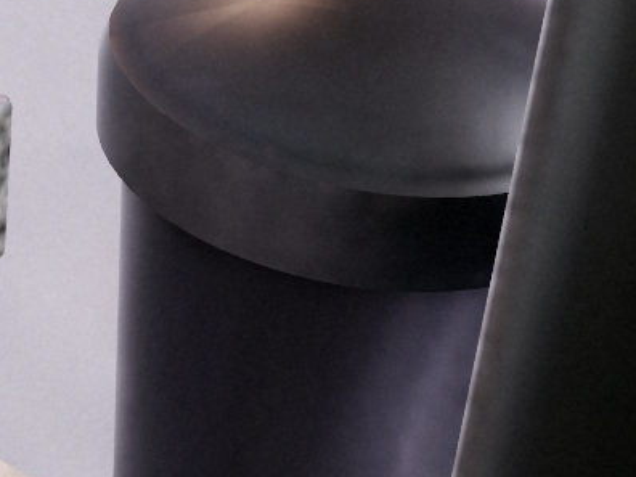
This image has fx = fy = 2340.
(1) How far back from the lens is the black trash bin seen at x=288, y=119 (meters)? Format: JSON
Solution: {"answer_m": 1.182}
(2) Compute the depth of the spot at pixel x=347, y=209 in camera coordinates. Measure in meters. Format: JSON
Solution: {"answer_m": 1.165}
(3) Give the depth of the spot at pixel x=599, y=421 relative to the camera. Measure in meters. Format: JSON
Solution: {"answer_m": 0.681}
